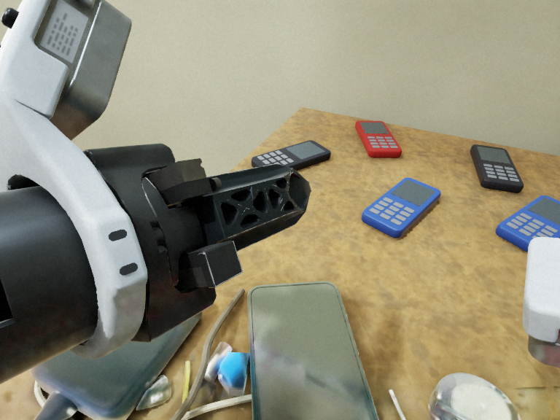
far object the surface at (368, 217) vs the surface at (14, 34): the surface at (368, 217)
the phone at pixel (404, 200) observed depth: 0.419m
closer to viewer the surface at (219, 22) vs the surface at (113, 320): the surface at (113, 320)
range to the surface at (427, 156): 0.537m
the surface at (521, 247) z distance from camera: 0.373m
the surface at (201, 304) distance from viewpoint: 0.124m
